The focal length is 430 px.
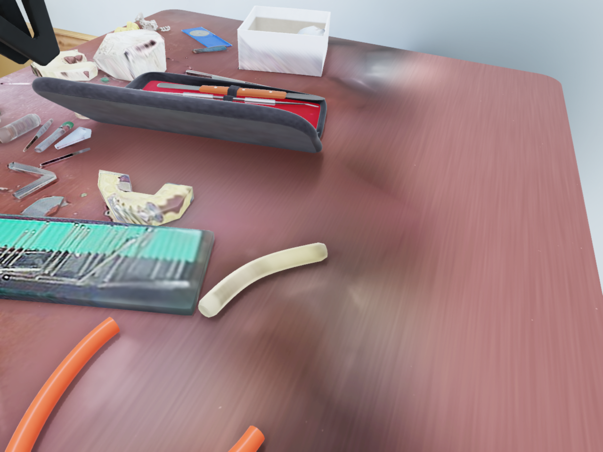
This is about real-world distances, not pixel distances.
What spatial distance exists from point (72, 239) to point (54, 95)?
120 millimetres

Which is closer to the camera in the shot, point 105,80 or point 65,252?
point 65,252

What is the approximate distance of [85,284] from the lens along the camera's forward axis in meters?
0.24

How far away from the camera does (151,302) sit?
9.29 inches

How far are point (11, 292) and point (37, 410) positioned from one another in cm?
8.0

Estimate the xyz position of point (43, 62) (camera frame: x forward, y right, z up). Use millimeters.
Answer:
(257, -154, 97)

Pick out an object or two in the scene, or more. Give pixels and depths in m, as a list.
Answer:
- yellow dental mold (155,206): 0.287 m
- grey scrap (46,209): 0.295 m
- white open box (278,30): 0.559 m
- green bur holder tray (150,258): 0.260 m
- orange handled pliers (30,430): 0.180 m
- white plaster block (128,52): 0.444 m

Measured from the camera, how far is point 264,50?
48.3 cm

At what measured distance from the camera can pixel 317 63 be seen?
0.49 metres

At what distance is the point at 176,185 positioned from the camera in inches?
12.12

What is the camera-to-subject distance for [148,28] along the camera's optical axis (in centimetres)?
57.8

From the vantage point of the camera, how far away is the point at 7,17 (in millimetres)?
261

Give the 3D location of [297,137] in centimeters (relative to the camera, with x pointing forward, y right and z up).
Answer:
(32.1, -0.3, 6.6)

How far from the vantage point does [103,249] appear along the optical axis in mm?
264

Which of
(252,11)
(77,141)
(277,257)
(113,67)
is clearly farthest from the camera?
(252,11)

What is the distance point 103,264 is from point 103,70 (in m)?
0.30

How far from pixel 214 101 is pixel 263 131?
1.71 inches

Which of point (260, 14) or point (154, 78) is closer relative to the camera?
point (154, 78)
